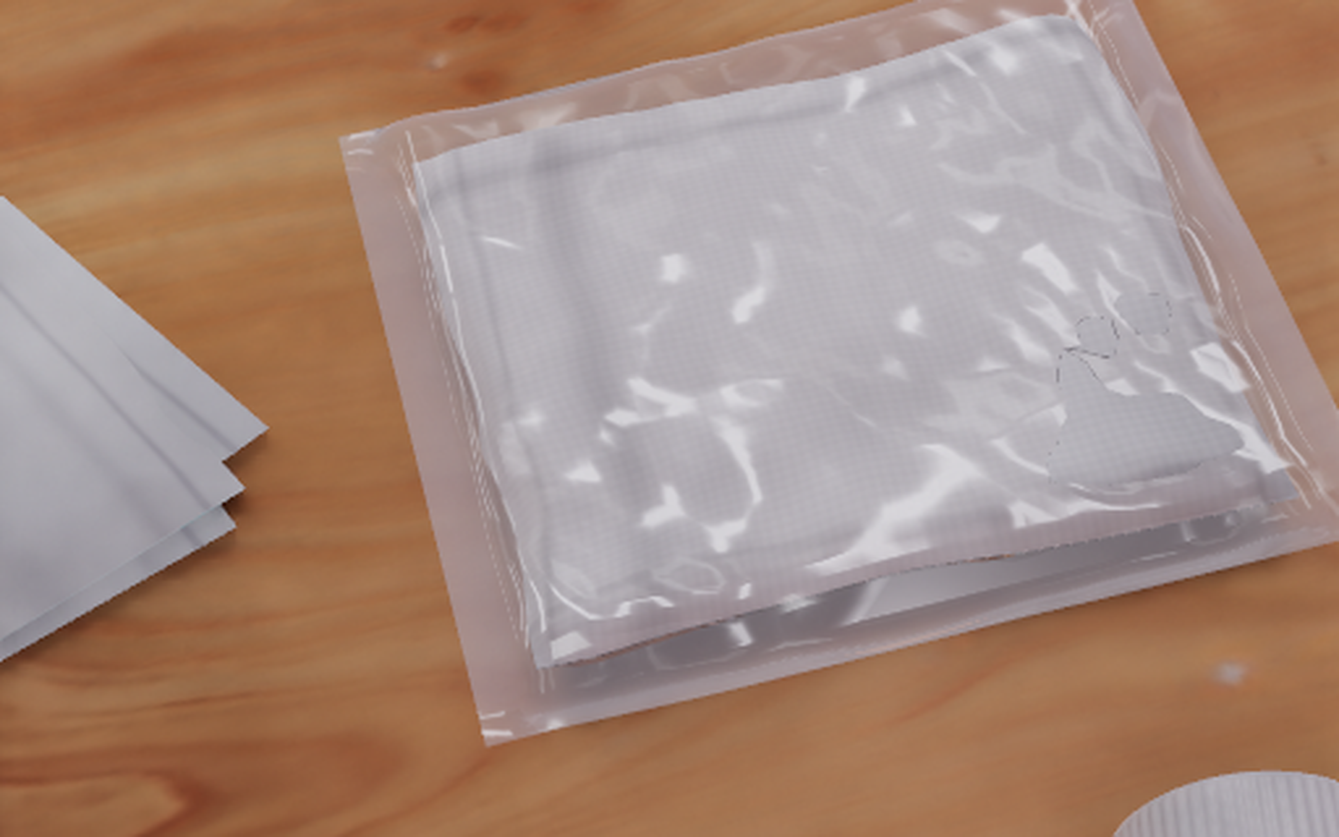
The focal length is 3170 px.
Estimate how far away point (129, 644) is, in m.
0.35
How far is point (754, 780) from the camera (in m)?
0.33
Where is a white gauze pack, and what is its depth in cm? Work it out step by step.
Position in the image: (843, 228)
Endpoints: (412, 441), (1252, 238)
Size in pixels = sqrt((1252 - 412)^2 + (441 - 238)^2) = 864 px
Actual size: about 9.8 cm
Distance = focal length * actual size / size in pixels = 3170 * 9.8 / 864 = 36.0 cm
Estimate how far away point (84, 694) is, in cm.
34.8
